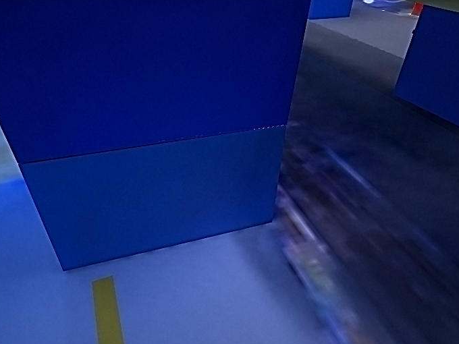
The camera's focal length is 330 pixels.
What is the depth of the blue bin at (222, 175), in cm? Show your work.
Actual size ≈ 66.7 cm
Edges: (40, 217), (278, 183)
Size in pixels = √((278 − 40)² + (217 − 183)²) = 240 px
Depth = focal length × actual size / size in pixels = 330 × 66.7 / 240 = 91.7 cm
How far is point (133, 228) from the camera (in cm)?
95.0
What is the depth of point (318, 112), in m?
1.802
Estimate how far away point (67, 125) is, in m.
0.719
